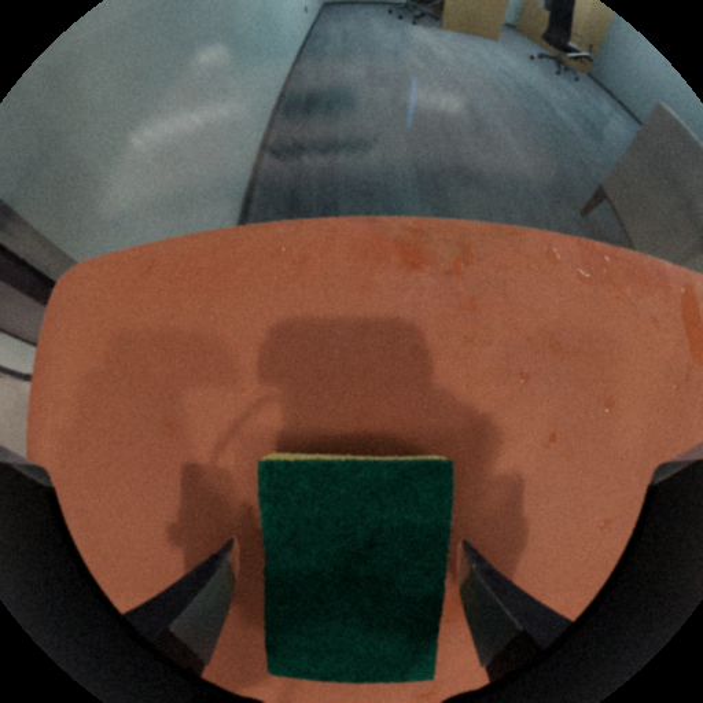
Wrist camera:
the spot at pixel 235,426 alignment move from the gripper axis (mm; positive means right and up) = -52, 38
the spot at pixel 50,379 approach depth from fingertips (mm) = 49
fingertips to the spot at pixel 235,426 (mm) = 76
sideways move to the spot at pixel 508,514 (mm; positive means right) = 75
